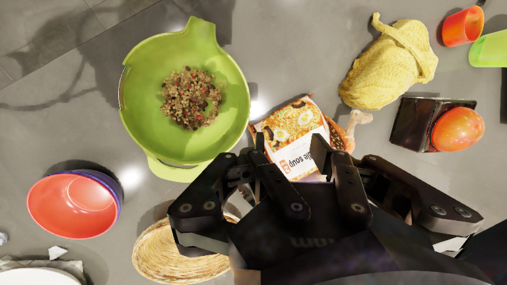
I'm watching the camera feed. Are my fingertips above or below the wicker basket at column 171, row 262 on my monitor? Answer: above
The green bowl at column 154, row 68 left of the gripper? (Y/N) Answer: Y
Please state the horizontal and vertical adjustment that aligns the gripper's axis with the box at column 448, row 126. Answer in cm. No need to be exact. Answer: 32 cm right and 5 cm down
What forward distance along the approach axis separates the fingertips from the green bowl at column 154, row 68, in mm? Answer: 156 mm
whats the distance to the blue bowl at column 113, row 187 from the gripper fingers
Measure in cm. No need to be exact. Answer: 35 cm
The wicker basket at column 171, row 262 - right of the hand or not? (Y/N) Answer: N
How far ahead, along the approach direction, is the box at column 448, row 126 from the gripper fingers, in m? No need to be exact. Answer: 0.15 m
